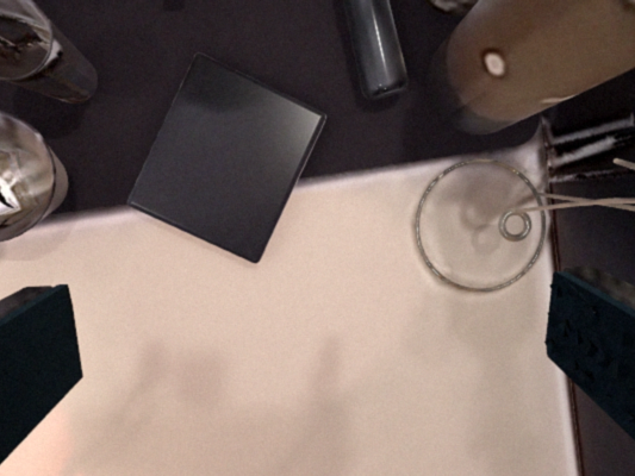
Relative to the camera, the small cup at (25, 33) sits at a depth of 250 mm.
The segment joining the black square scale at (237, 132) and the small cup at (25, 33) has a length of 122 mm.
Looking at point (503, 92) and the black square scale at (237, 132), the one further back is the black square scale at (237, 132).
